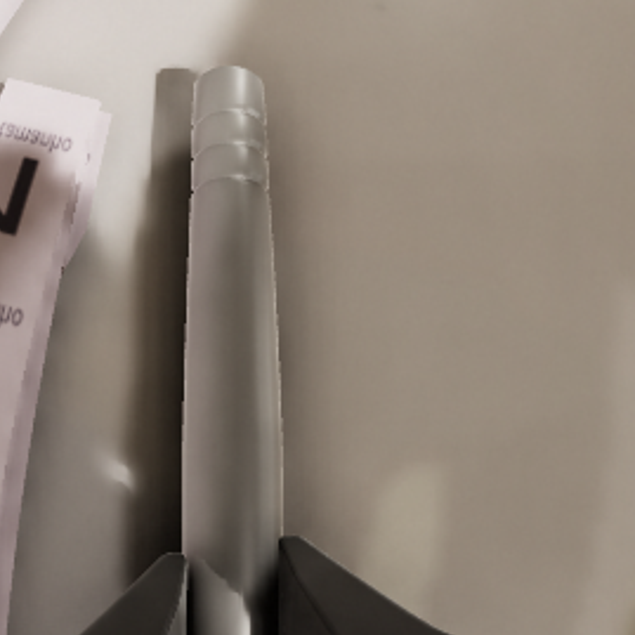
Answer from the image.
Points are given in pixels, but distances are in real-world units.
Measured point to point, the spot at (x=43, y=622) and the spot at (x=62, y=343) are 4.0 cm apart.
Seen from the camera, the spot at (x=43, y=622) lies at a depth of 6.8 cm.
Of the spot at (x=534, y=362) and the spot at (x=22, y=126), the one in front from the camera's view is the spot at (x=22, y=126).
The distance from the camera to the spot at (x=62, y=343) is 7.7 cm.
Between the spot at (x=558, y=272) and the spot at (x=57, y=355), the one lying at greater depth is the spot at (x=558, y=272).
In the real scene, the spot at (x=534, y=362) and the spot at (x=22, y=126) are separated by 9.0 cm, point to point.
